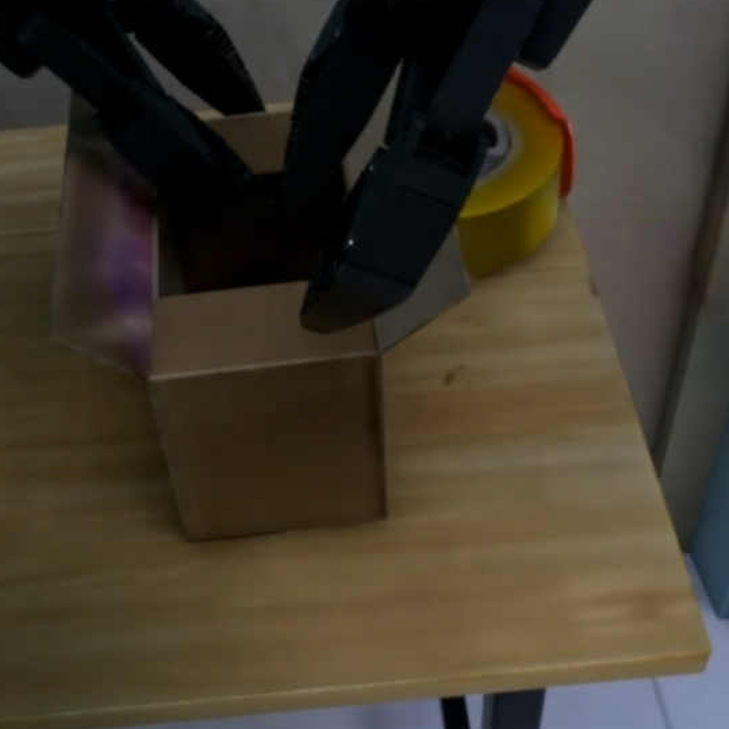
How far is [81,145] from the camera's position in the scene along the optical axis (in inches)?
21.37

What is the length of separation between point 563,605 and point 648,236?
0.665m

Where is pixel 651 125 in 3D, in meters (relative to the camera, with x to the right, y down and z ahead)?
(0.246, -0.204, 1.038)

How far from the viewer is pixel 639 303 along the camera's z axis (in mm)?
1189

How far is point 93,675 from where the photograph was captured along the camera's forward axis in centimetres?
51.2

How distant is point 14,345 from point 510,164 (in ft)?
0.969

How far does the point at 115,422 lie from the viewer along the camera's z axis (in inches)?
24.19

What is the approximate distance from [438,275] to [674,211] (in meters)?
0.689

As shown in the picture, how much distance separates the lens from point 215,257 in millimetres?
659

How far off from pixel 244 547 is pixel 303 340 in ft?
0.407

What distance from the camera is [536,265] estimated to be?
0.683 metres

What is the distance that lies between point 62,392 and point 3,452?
0.156 feet

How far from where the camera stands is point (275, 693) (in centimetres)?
50.3

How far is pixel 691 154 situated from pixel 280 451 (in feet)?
2.217

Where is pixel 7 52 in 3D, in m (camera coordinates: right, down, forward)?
(-0.147, -0.128, 0.488)

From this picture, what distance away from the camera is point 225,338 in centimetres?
48.9

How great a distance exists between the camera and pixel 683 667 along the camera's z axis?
516mm

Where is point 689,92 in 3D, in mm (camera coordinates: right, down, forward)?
(272, -227, 1018)
